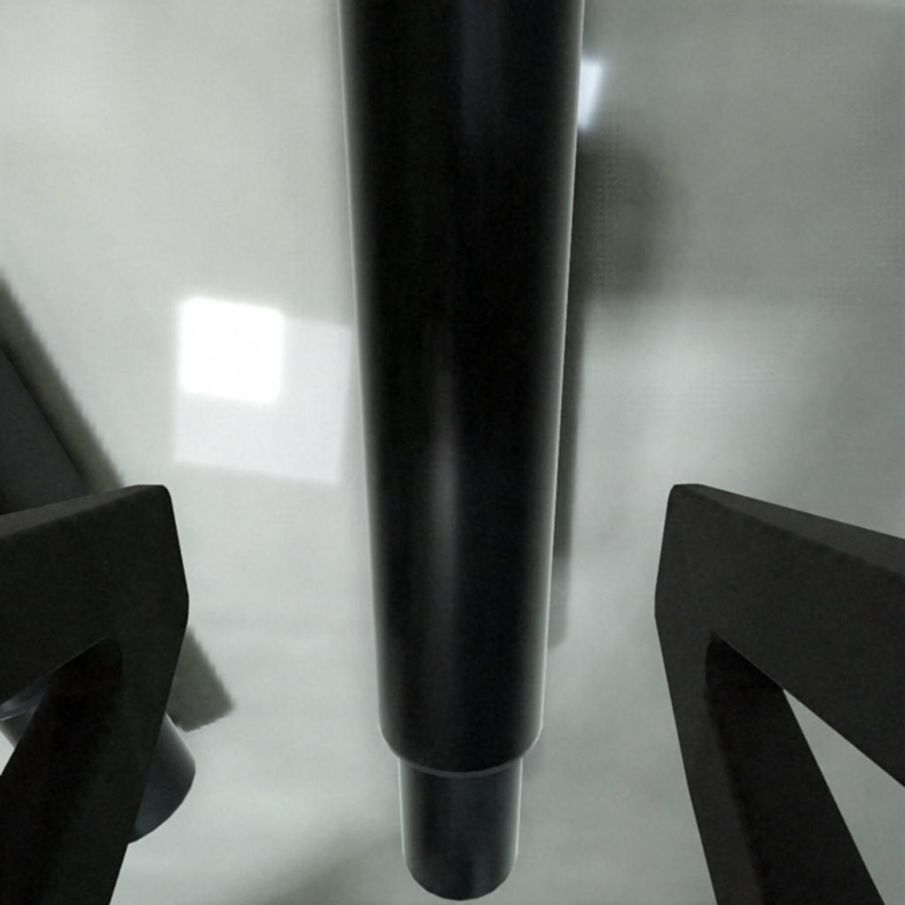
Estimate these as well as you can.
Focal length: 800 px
end effector approach offset of the black support pole located at (x=474, y=486) ... 2.7 cm
fingertip plane to point (x=513, y=786) ... 3.3 cm
distance from fingertips to point (x=610, y=5) ... 7.6 cm
depth of point (x=153, y=196) ... 11.4 cm
L/R of point (x=153, y=196) w.r.t. gripper ... left
lateral move to align with the black support pole located at (x=474, y=486) ... 0.6 cm to the right
point (x=513, y=786) left or right of hand ... right
required vertical end effector shift to point (x=513, y=786), wrist frame ... 6.9 cm down
